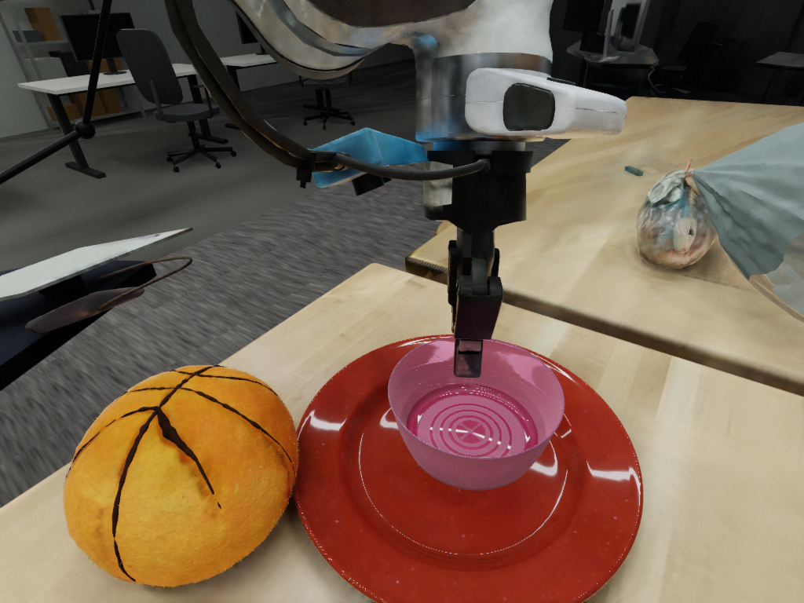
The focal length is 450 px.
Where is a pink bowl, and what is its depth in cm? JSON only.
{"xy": [434, 407], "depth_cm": 35.3}
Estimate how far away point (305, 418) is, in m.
0.364
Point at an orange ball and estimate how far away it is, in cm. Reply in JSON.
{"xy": [210, 444], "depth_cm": 25.6}
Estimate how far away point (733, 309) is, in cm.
52.2
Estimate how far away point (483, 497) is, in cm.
32.6
